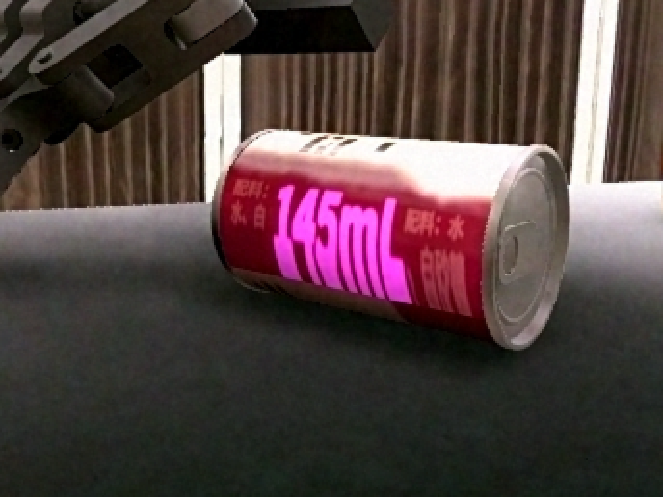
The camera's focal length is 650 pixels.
Q1. is the camera less than 400mm away from the drink can near [322, 220]
Return a boolean.
A1. true

Q2. From the viewpoint of this shot, is the point at [369, 185] under 90mm away? Return a boolean.
A2. false

Q3. How far is the point at [357, 18] from me, looking through this camera?
A3. 267mm

Q4. depth from camera for the point at [532, 66]
A4. 901mm

Q5. What depth would a depth sensor at the camera report for the point at [467, 232]?
A5. 141mm

